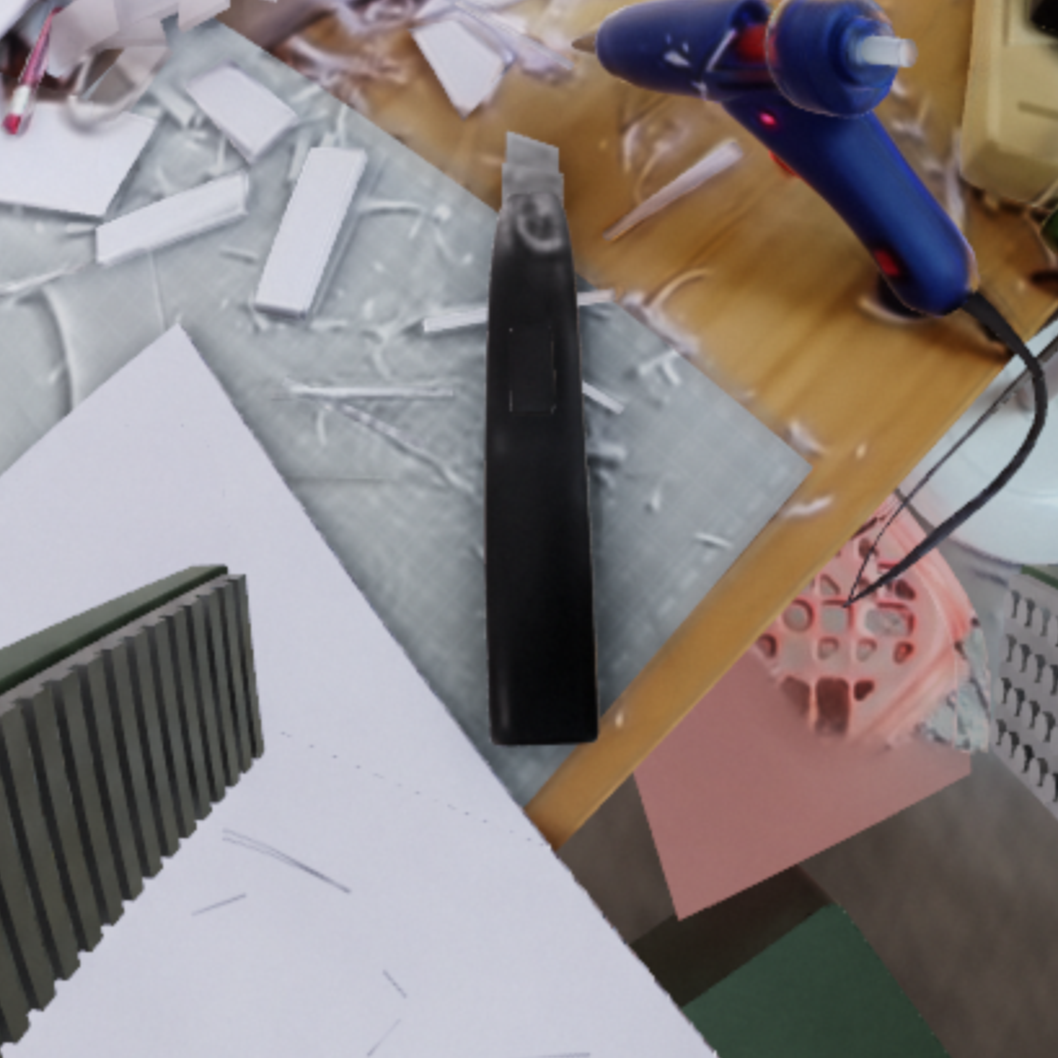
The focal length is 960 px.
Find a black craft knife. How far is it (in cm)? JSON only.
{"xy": [521, 373], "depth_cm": 24.6}
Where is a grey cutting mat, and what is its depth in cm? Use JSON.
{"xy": [399, 513], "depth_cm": 26.6}
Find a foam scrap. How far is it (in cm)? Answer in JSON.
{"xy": [296, 252], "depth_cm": 26.2}
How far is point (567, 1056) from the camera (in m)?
0.26
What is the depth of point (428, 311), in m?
0.27
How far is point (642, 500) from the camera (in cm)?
26.6
